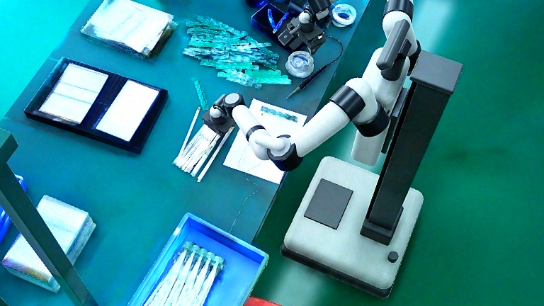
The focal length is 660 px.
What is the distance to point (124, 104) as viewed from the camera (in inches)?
89.35

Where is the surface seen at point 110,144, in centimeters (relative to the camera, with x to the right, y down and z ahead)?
(-54.8, -3.0, 223.0)

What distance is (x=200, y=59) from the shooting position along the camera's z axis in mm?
2441

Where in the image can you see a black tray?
(105, 97)

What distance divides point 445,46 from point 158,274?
217.1cm

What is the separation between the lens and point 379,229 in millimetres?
2622

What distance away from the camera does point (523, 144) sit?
317.6 centimetres

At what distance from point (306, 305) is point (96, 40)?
53.45 inches

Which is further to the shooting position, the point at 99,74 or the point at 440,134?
the point at 440,134

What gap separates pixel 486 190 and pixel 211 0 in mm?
1529

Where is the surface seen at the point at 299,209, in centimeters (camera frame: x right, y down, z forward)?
(11.5, 23.8, 277.1)

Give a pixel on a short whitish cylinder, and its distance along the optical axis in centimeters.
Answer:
[304, 71], 241.5 centimeters

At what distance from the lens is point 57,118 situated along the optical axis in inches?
88.27

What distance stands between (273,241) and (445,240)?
764 millimetres

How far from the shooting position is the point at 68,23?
349.4 centimetres

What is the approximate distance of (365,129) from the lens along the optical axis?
6.140ft

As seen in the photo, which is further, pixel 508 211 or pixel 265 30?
pixel 508 211

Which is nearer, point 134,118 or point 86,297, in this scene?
point 86,297

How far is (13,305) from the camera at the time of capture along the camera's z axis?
1.947 meters
